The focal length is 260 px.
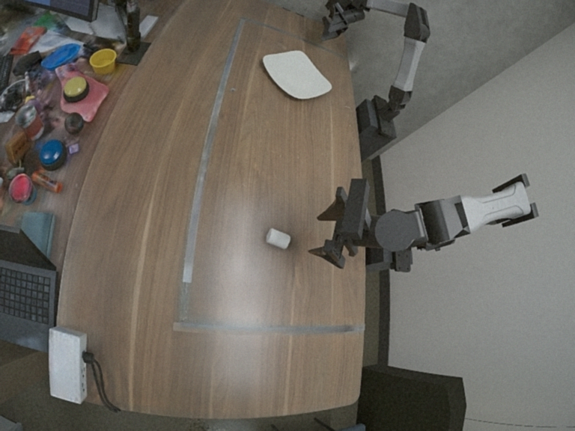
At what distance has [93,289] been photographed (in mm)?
408

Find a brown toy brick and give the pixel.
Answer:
(19, 143)

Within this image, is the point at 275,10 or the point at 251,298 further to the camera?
the point at 275,10

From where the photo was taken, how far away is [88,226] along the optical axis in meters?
0.436

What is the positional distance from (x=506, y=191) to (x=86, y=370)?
2.883 ft

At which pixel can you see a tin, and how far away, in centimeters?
(35, 126), 41.7 centimeters

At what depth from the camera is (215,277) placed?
20.70 inches

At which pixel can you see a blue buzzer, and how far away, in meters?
(52,160), 0.437 meters

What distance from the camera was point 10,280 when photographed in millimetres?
337

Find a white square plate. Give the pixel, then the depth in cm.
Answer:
[290, 67], 80.3 cm

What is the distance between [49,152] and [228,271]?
53.4 cm

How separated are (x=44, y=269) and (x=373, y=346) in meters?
1.876

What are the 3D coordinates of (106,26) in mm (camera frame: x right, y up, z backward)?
(-654, 684, -610)

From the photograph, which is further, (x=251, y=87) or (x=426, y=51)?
(x=426, y=51)

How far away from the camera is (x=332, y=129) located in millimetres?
796

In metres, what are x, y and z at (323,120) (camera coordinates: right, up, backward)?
(0.113, 0.301, -0.791)

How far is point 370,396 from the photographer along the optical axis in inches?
53.92

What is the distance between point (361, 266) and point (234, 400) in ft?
1.549

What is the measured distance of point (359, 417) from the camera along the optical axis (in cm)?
139.5

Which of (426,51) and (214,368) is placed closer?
(214,368)

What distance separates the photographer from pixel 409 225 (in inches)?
12.93
